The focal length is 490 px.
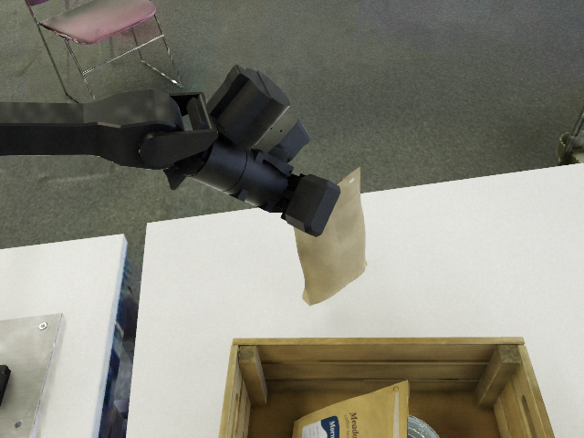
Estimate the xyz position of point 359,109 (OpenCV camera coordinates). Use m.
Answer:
(0.335, -0.549, 2.463)

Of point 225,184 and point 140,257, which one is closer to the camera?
point 225,184

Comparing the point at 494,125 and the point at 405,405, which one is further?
the point at 494,125

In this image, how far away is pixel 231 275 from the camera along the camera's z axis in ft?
2.814

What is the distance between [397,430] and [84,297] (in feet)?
1.821

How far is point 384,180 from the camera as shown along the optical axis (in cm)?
208.7

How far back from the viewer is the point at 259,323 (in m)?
0.787

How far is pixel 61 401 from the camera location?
697mm

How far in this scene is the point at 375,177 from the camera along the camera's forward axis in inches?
82.77

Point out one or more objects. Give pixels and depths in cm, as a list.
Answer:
- mauve chair [86, 37]: 220.3 cm

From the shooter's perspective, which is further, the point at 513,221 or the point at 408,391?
the point at 513,221

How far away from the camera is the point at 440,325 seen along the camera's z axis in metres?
0.765

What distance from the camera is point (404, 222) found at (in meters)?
0.920

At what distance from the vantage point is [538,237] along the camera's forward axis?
2.871 feet

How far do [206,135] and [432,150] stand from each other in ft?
6.203

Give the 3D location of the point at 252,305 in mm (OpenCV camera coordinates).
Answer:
(-65, 142, 812)

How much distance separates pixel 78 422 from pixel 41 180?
181.8 centimetres

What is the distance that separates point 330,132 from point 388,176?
1.314 ft
